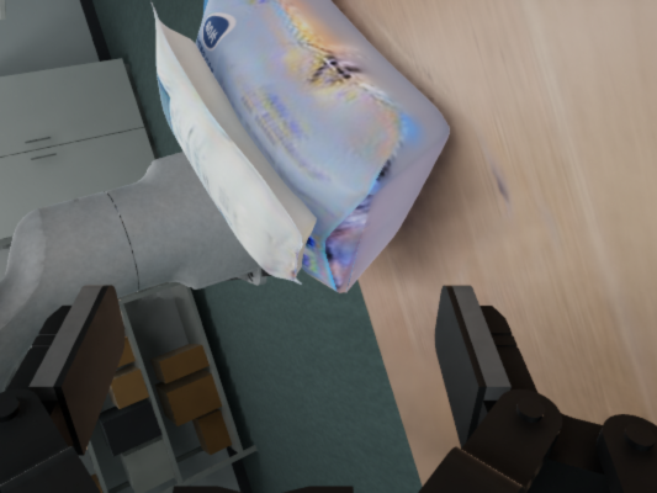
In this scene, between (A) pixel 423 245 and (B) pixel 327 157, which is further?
(A) pixel 423 245

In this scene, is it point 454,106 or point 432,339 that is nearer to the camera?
point 454,106

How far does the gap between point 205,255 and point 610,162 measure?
1.382ft

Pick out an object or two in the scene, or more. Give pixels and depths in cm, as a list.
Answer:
- white plastic pack (264,224): 33.0 cm

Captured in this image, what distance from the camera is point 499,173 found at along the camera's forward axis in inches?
13.21

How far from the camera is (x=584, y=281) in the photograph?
309 mm

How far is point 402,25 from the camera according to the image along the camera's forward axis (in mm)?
366

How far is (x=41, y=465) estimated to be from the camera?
9.5 cm

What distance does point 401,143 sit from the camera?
322 millimetres

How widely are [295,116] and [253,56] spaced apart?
0.190 feet

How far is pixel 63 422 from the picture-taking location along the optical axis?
12.1cm

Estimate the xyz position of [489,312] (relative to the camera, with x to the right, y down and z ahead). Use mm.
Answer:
(40, 16, 146)

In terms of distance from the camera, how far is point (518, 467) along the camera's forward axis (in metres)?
0.10

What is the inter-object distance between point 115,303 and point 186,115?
0.23 m

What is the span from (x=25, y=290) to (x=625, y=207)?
0.48 meters

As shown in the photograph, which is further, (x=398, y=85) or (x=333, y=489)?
(x=398, y=85)

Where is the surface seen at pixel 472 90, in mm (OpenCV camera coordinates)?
(82, -89, 334)

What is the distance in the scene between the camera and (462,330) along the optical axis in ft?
0.44
